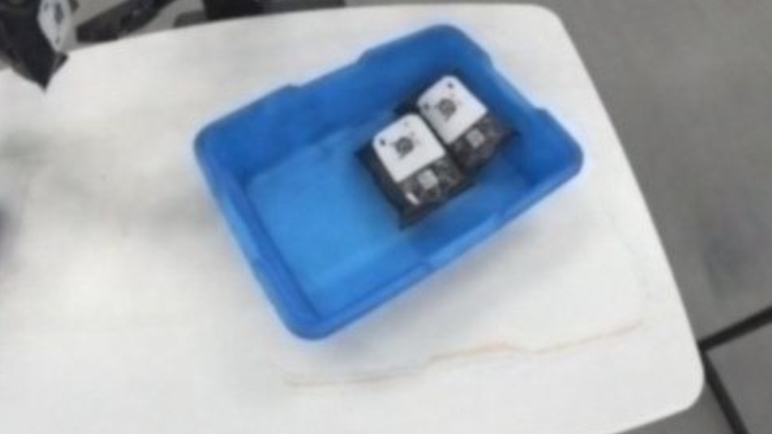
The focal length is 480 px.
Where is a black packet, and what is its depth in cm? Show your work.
Pixel: (406, 184)
Endpoints: (378, 189), (443, 148)
Apparent size = sqrt((443 - 378)^2 + (189 - 148)^2) = 77 px
Real size: about 7.5 cm
Depth = focal length * real size / apparent size = 480 * 7.5 / 77 = 46.8 cm
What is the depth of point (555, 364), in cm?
42.6
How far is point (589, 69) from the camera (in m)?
1.74
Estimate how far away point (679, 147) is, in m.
1.61
